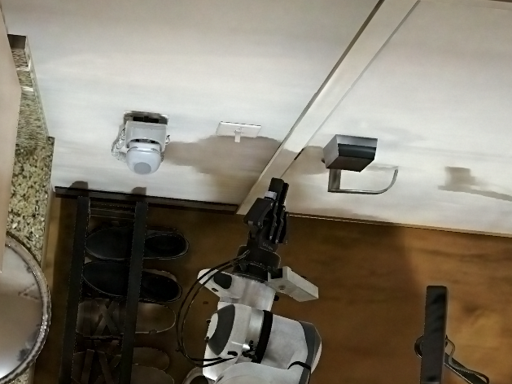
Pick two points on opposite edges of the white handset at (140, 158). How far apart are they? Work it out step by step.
True size ≈ 5.7 cm
Opposite edges: (126, 158), (161, 158)
Size in pixels = 161 − 126 = 35 px
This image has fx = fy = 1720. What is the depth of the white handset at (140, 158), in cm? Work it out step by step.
Distance from the camera = focal length × true size ÷ size in pixels = 1720 × 5.7 ÷ 35 = 280.1 cm
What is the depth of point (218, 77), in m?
2.460
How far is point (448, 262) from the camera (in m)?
4.093
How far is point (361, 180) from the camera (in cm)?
339.6
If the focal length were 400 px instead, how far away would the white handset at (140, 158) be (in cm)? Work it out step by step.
Distance from the camera = focal length × true size ÷ size in pixels = 400 × 5.7 ÷ 35 = 65.1 cm
